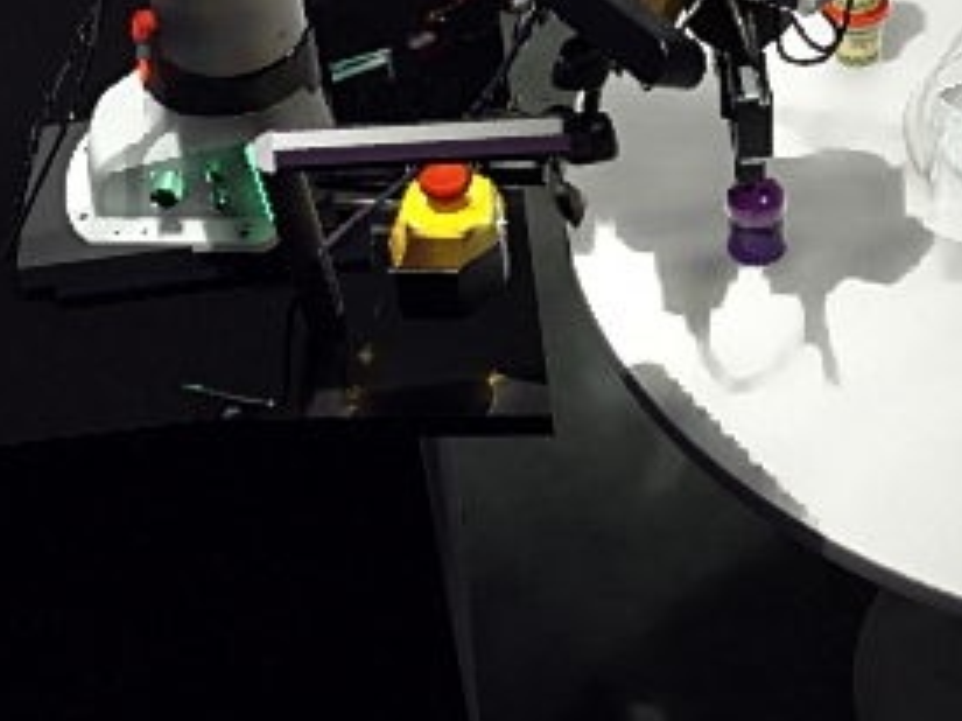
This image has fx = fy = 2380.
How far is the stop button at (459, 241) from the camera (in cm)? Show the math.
True span ≈ 8.6 cm
Endpoints: (388, 241), (506, 241)
Apparent span = 506 − 388 = 118 px
Distance = focal length × true span / apparent span = 2380 × 8.6 / 118 = 173.5 cm
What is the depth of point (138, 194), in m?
1.816
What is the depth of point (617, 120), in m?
1.985
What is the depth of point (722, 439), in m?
1.710
